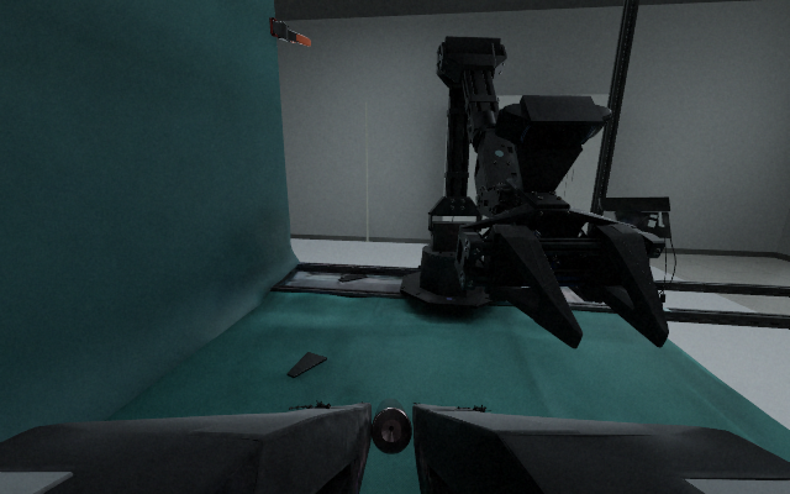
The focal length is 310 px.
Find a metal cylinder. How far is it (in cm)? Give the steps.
Location: (390, 436)
Edges: (371, 426), (411, 426)
Apparent size = 411 − 371 = 40 px
Actual size ≈ 1.1 cm
Depth = focal length × actual size / apparent size = 310 × 1.1 / 40 = 8.5 cm
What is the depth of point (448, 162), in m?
0.595
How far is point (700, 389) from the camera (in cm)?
39.1
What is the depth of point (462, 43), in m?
0.501
